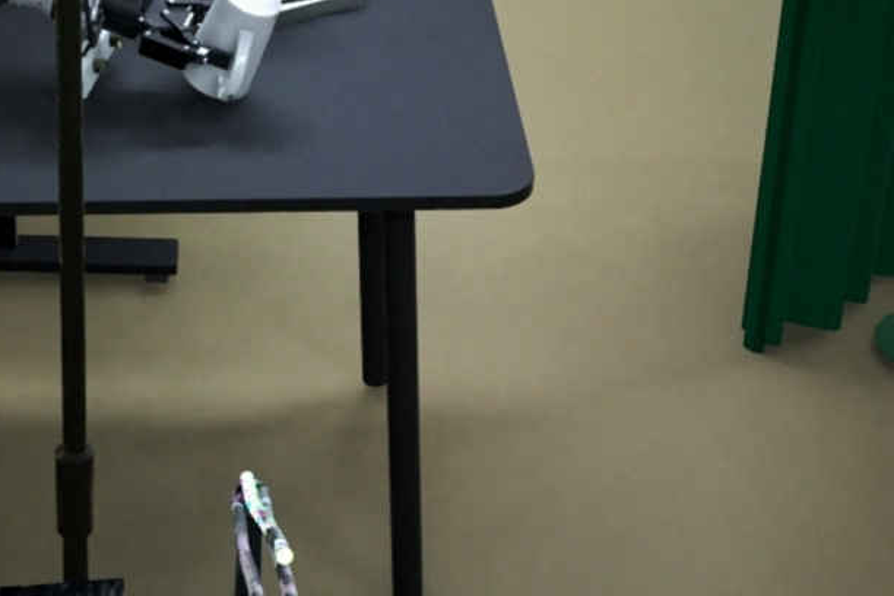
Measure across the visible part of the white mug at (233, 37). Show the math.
Actual size ≈ 7.8 cm
Opposite edges: (201, 24), (264, 50)
Apparent size = √((264 − 201)² + (50 − 24)²) = 68 px
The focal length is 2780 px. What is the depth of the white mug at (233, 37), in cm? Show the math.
Depth = focal length × actual size ÷ apparent size = 2780 × 7.8 ÷ 68 = 318.9 cm
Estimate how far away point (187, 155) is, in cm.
317.0
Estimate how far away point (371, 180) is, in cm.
312.4
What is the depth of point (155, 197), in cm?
309.6
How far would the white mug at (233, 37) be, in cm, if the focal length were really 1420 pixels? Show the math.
Depth = focal length × actual size ÷ apparent size = 1420 × 7.8 ÷ 68 = 162.9 cm
